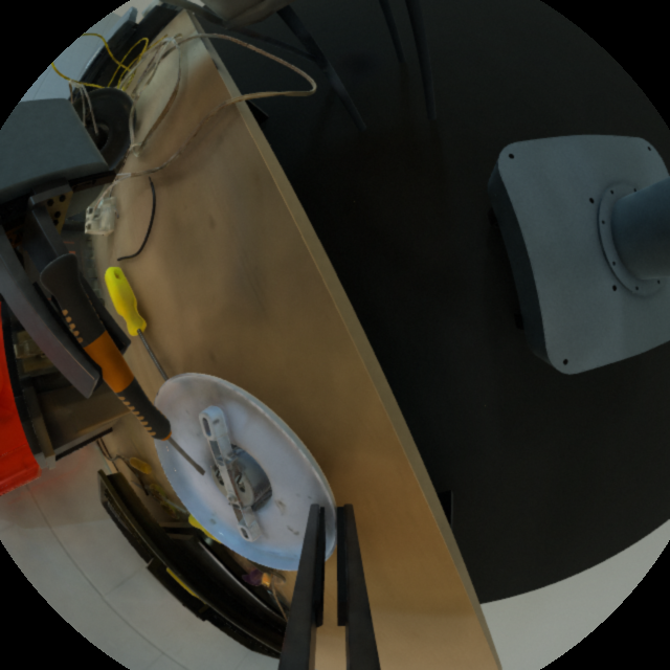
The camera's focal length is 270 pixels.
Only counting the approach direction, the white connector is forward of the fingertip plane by 13.4 cm.
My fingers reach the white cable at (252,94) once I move 6.2 cm to the left, 27.0 cm up and 7.4 cm forward.
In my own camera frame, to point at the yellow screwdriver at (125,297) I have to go up.
